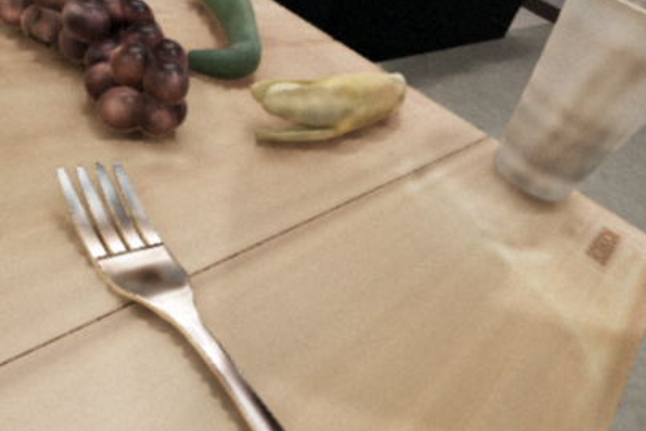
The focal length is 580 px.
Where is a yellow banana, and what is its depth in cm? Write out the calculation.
Location: (366, 101)
Edge pixels: (327, 77), (332, 135)
Apparent span = sqrt((332 - 327)^2 + (135 - 77)^2) = 58 px
Physical span ≈ 3.2 cm
Depth = focal length * physical span / apparent span = 580 * 3.2 / 58 = 32.0 cm
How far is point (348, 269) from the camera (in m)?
0.24
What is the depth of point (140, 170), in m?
0.24
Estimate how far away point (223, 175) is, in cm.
26.5
